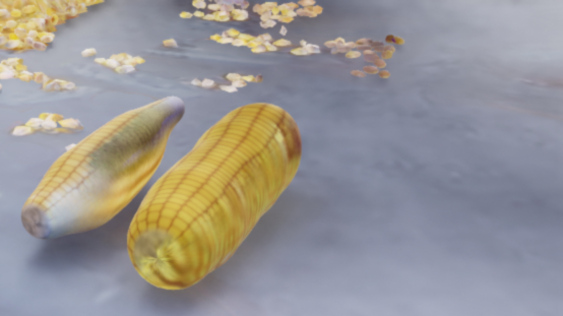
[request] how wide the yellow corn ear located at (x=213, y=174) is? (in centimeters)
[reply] 5
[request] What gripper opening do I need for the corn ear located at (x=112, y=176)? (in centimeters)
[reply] 4
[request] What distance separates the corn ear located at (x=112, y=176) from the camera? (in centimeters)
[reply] 76
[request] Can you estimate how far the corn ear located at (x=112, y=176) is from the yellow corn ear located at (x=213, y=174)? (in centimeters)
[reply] 6
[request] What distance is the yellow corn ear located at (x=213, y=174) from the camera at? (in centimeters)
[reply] 72
